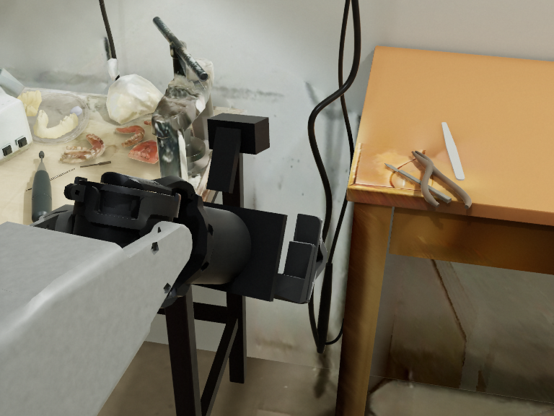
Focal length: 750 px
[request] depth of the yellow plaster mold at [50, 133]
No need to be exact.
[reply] Its depth is about 116 centimetres.
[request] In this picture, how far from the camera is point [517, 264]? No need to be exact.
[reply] That's 90 centimetres.
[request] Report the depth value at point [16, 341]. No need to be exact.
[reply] 35 centimetres, roughly.
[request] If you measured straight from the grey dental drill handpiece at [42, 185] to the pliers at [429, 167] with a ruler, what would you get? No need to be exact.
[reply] 52 centimetres or so.
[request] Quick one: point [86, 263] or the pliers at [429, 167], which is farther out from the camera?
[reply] The farther one is the pliers at [429, 167].
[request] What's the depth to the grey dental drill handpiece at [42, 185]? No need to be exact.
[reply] The depth is 103 centimetres.
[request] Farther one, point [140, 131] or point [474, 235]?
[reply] Point [140, 131] is the more distant one.
